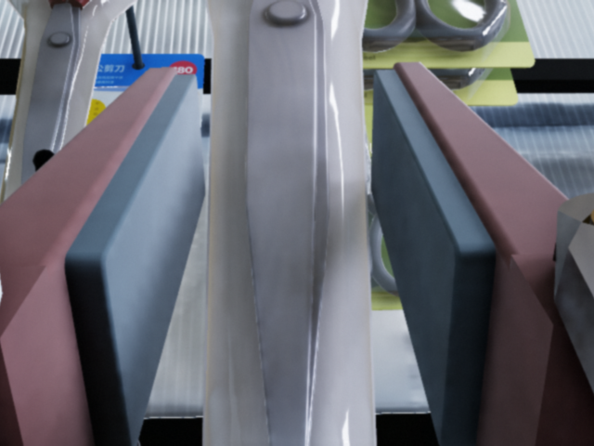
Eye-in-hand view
Input: Does the camera see the surface at [14, 59] at a greater distance than the surface at [503, 181]?
Output: yes
Input: distance camera the surface at [180, 366]
Answer in a sentence.
Output: I'd estimate 422 millimetres.
Input: i need the depth for the surface at [94, 250]
Tell me briefly.
Output: 55 millimetres from the camera.
Input: which one closer to camera, the surface at [516, 97] or the surface at [162, 295]? Tell me briefly.
Output: The surface at [162, 295], it seems.
Input: The surface at [194, 37] is how far from the camera? Tell me briefly.
Output: Roughly 587 millimetres from the viewpoint.
Input: For the log: distance between the surface at [14, 59] and the surface at [94, 250]? Tell me briefly.
Output: 462 millimetres
Input: Please compute the straight-line distance between the surface at [180, 366] and the surface at [503, 181]. Tell me briefly.
Output: Approximately 378 millimetres.
